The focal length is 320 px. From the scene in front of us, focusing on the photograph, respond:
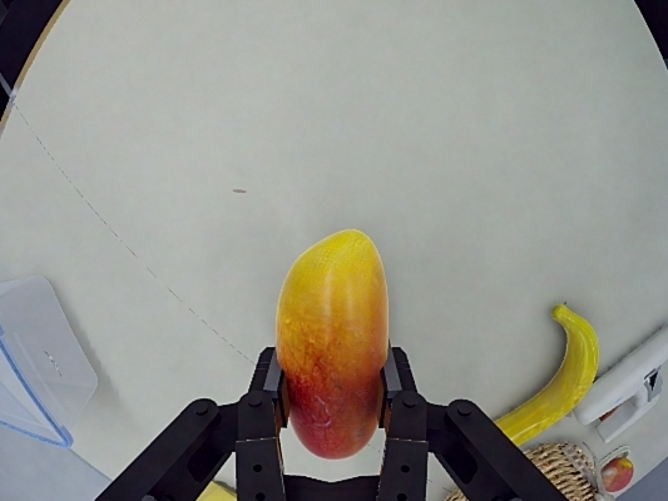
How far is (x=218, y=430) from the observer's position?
0.09 meters

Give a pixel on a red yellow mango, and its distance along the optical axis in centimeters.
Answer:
[340, 313], 10.1 centimeters

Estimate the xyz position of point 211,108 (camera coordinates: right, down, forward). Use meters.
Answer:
(-0.066, -0.077, 0.155)

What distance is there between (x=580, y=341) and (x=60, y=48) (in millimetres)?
423

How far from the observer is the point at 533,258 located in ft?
0.60

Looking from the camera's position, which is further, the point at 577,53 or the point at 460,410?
the point at 577,53

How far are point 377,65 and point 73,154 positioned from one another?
0.649 feet

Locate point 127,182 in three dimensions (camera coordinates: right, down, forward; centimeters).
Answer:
(-12.7, -4.3, 16.8)

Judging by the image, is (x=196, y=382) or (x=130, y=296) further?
(x=196, y=382)

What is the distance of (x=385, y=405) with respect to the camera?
108 mm

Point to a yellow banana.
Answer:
[580, 337]

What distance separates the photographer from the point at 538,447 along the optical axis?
0.842 feet

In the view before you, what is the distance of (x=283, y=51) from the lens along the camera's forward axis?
0.14 metres

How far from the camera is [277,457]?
0.07m

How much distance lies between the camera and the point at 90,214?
0.573 ft

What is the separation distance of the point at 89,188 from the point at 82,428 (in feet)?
1.02

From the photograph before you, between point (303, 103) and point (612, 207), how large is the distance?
0.714ft

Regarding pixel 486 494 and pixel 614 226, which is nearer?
pixel 486 494

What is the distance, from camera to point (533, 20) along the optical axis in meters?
0.13
